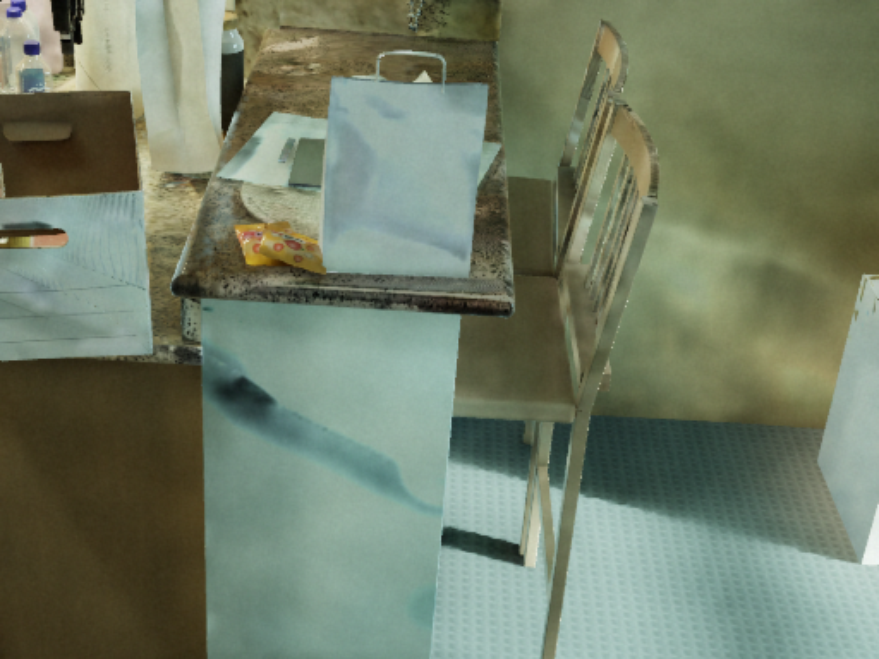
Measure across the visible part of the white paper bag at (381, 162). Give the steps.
Physical span ~ 22.1 cm
Opposite edges: (323, 157), (478, 171)
Span in pixels = sqrt((478 - 323)**2 + (171 - 157)**2) = 156 px
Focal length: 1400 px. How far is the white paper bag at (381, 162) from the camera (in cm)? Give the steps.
Depth = focal length * physical span / span in pixels = 1400 * 22.1 / 156 = 198.3 cm
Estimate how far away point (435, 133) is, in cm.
196.1
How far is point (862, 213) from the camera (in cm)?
327.8
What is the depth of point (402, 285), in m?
2.043
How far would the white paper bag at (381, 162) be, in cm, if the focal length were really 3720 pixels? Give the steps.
Depth = focal length * physical span / span in pixels = 3720 * 22.1 / 156 = 527.0 cm
